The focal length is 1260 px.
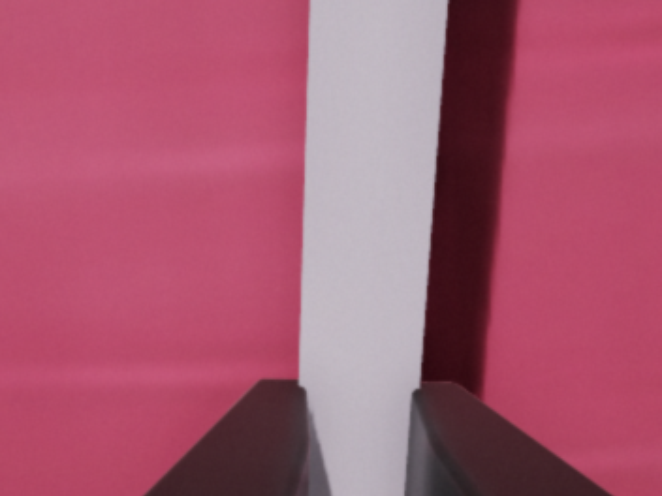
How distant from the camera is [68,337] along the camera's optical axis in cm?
13.8

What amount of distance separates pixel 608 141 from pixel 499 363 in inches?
1.09

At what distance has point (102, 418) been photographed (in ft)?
0.467

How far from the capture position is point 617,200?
13.3cm

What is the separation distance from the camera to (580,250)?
136 mm

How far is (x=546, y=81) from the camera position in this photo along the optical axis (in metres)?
0.128

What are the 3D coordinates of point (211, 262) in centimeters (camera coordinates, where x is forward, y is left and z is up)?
(13.5, 1.3, -0.2)

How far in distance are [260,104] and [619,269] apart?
0.042m

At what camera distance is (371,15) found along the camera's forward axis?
9.2 centimetres

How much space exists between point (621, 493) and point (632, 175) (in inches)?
1.56

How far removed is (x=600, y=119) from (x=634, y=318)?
0.024 meters

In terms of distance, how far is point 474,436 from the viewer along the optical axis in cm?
9.4

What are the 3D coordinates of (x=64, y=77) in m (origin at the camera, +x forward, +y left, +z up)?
(0.126, 0.027, 0.017)

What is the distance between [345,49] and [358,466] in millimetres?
36

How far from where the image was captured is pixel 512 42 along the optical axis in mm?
126

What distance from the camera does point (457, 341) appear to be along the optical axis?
140 mm

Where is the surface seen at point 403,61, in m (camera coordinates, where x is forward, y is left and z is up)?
(0.093, -0.005, 0.014)

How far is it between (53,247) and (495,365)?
5.0 cm
